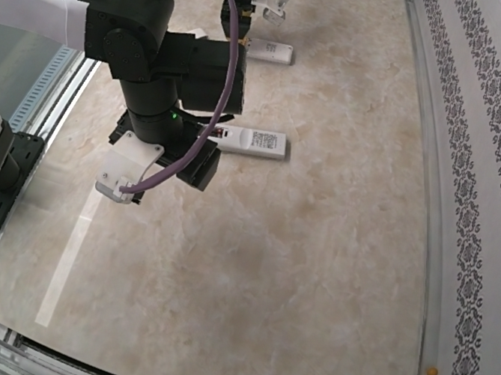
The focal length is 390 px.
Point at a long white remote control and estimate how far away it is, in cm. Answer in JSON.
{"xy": [264, 148], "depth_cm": 68.1}
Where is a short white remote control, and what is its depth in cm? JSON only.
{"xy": [277, 52], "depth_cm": 82.9}
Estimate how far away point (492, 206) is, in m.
0.48
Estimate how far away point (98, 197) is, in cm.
63.5
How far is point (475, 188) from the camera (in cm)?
54.2
